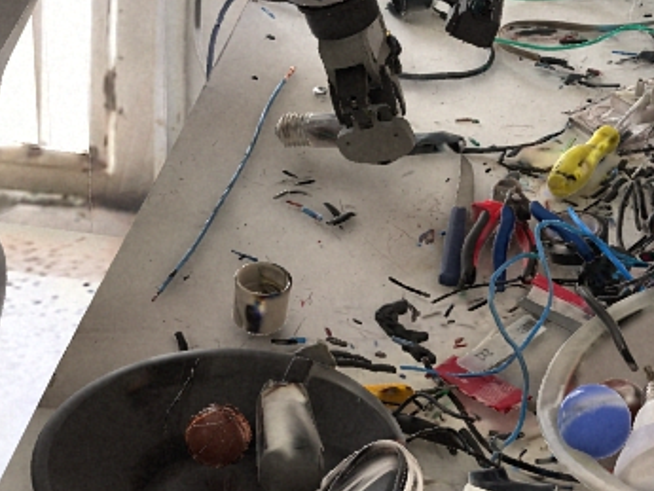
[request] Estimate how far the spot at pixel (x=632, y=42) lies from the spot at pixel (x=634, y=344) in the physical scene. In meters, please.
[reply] Roughly 0.53 m
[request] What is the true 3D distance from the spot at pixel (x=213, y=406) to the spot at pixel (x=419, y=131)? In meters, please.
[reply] Roughly 0.46 m
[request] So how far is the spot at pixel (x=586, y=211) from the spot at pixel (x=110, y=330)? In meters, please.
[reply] Roughly 0.41 m
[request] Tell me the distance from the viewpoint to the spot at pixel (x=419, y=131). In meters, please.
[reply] Roughly 1.95 m
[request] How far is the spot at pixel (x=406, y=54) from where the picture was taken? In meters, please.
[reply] Roughly 2.06 m
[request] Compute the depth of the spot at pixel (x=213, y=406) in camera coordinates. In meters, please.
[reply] Roughly 1.56 m
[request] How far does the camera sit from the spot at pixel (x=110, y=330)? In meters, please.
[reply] Roughly 1.69 m
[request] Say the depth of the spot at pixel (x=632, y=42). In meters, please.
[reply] Roughly 2.09 m
